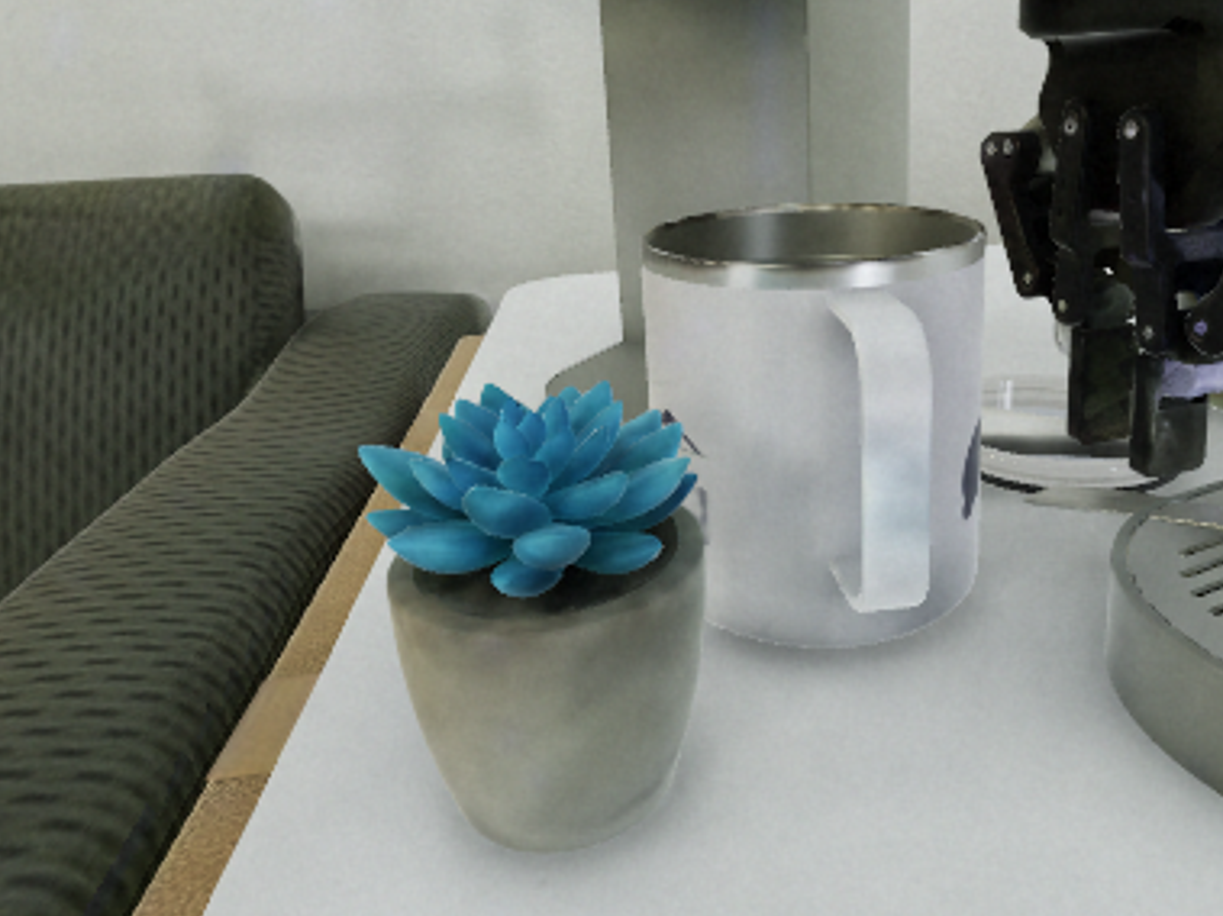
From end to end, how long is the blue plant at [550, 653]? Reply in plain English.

About 8.5 centimetres, I think.

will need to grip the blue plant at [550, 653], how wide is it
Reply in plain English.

I'd put it at 5.6 centimetres.

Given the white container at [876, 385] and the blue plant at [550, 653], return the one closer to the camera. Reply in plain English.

Going with the blue plant.

